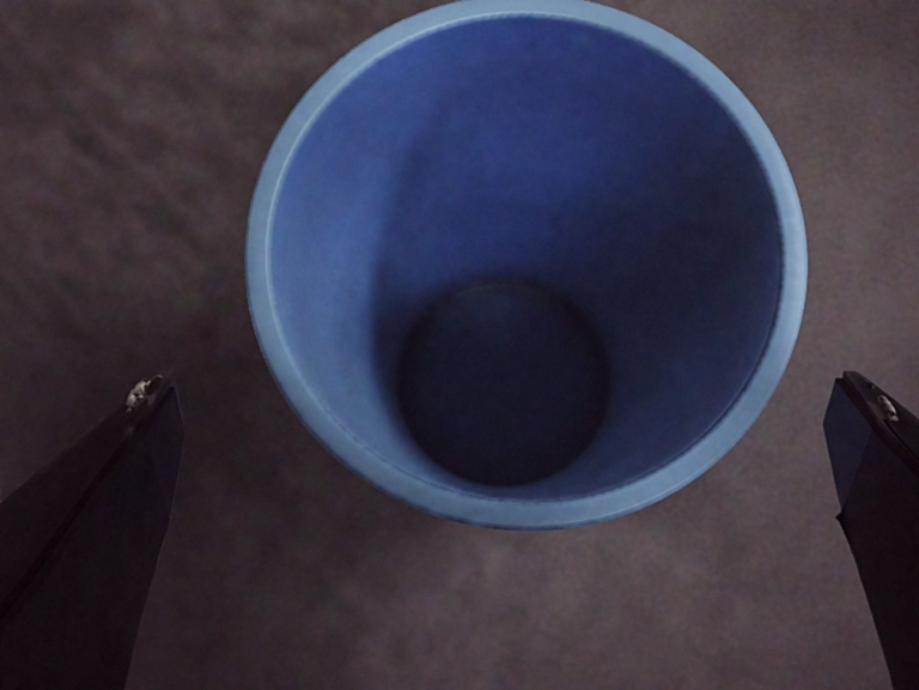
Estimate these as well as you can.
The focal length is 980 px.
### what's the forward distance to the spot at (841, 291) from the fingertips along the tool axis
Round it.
4 inches

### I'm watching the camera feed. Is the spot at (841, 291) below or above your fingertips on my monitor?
above

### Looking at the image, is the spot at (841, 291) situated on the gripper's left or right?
right

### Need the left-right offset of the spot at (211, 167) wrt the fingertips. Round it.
left 3 inches

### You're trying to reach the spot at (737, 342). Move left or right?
right

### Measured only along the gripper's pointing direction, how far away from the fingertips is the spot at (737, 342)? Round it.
1 inch

